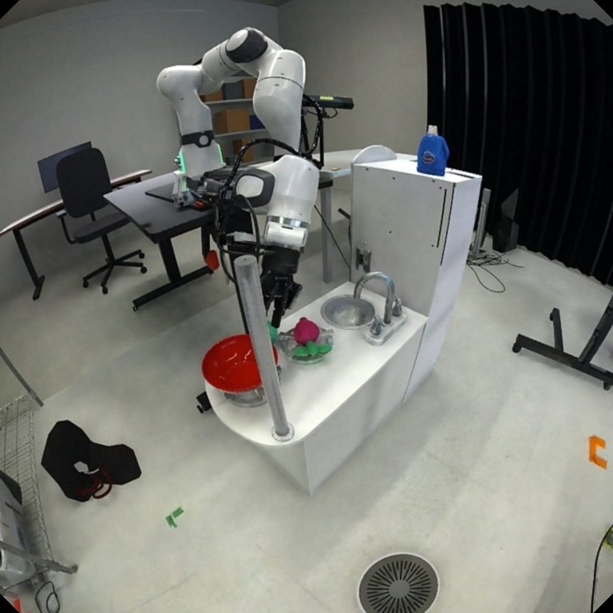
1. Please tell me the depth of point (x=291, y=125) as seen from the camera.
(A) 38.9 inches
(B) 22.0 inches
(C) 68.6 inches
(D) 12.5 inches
B
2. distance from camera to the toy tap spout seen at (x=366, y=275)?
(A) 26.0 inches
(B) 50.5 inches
A
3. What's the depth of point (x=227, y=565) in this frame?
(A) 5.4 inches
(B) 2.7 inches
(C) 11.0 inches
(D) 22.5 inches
D
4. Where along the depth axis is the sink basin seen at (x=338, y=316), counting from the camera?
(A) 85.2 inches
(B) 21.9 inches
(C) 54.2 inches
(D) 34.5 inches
D
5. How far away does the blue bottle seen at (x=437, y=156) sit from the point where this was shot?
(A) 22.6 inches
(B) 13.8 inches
A
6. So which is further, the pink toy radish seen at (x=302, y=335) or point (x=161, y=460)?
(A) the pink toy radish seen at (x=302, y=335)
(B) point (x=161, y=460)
B
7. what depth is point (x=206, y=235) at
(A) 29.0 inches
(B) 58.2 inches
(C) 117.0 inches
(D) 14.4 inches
A
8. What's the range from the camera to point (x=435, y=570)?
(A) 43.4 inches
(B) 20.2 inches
B
